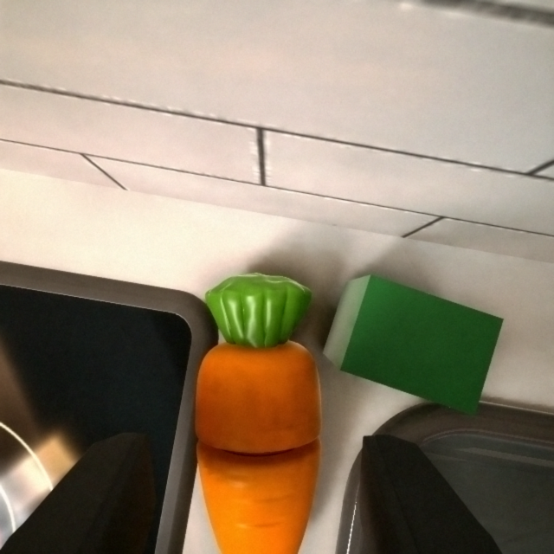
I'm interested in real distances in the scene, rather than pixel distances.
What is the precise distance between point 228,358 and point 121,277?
0.188 ft

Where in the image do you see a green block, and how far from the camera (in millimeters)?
(381, 318), 111 millimeters

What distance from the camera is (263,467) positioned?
109mm

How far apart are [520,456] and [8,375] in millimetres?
220

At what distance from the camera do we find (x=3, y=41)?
0.062 meters

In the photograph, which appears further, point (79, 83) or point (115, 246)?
point (115, 246)

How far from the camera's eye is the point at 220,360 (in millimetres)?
117

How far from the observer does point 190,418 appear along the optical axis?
0.143 m

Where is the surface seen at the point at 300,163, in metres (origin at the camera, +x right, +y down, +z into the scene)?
(0.005, -0.025, 0.092)

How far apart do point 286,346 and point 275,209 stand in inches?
1.84

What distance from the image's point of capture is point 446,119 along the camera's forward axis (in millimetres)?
63

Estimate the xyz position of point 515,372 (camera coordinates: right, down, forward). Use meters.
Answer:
(0.083, 0.033, 0.148)

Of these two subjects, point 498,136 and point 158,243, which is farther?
point 158,243

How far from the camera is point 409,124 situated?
0.066 m

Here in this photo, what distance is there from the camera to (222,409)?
0.112 metres

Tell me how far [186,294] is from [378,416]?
3.08 inches

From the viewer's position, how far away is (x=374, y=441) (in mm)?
99

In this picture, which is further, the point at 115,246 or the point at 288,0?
the point at 115,246
